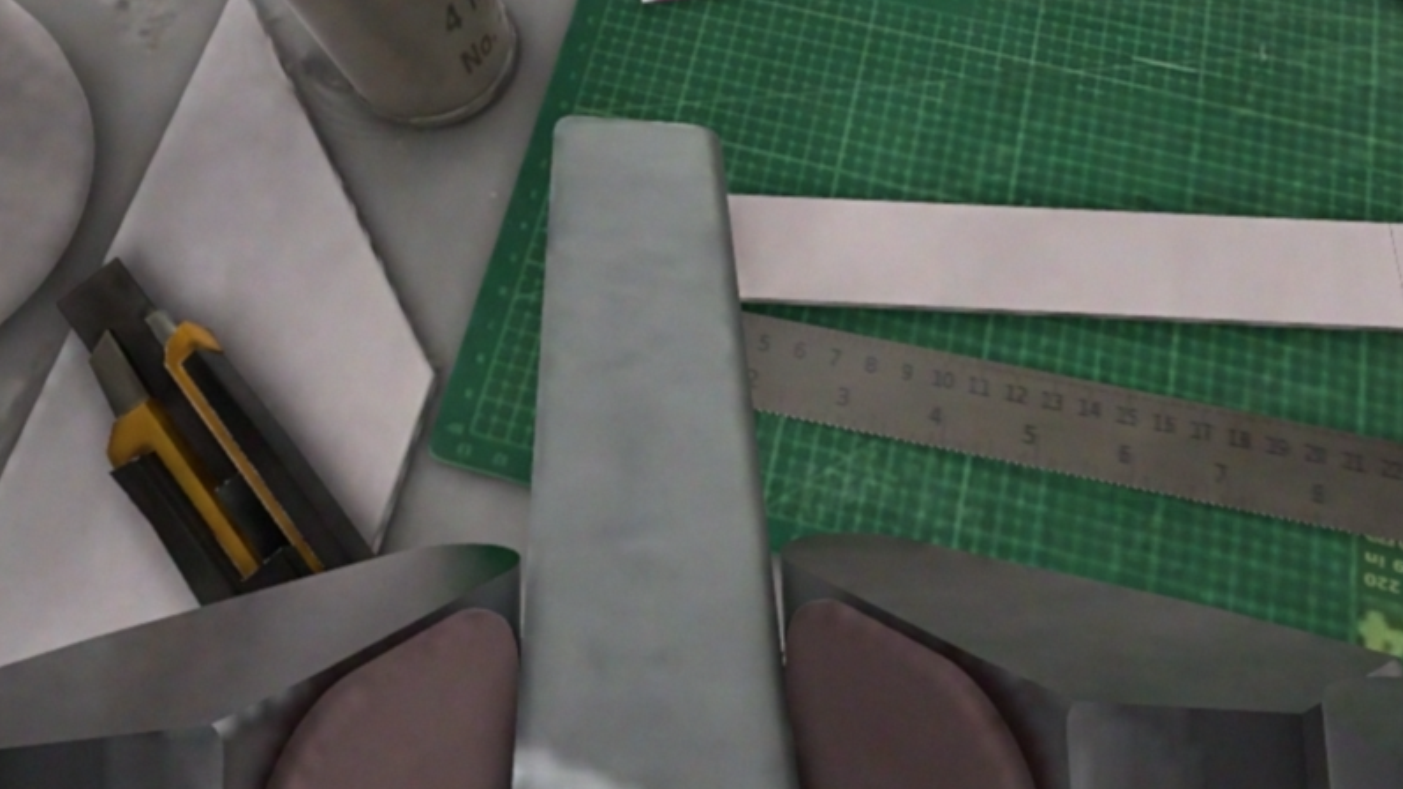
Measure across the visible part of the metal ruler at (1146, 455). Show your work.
True size: about 2.7 cm
Opposite edges: (1140, 489), (1159, 394)
Apparent size = sqrt((1159 - 1140)^2 + (489 - 394)^2) = 97 px
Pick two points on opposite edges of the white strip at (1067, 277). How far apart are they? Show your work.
True size: about 3.1 cm
Opposite edges: (1066, 316), (1070, 209)
Apparent size = sqrt((1070 - 1066)^2 + (316 - 209)^2) = 107 px
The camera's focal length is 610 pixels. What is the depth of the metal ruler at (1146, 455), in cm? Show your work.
Distance from the camera = focal length * true size / apparent size = 610 * 2.7 / 97 = 17.0 cm
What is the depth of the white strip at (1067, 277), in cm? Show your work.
Distance from the camera = focal length * true size / apparent size = 610 * 3.1 / 107 = 17.7 cm
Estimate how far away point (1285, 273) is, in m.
0.17
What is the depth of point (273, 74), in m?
0.19
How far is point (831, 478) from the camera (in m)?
0.17
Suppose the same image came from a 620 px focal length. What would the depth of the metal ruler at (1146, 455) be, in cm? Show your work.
Distance from the camera = focal length * true size / apparent size = 620 * 2.7 / 97 = 17.3 cm
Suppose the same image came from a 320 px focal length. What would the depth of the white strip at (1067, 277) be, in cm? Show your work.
Distance from the camera = focal length * true size / apparent size = 320 * 3.1 / 107 = 9.3 cm
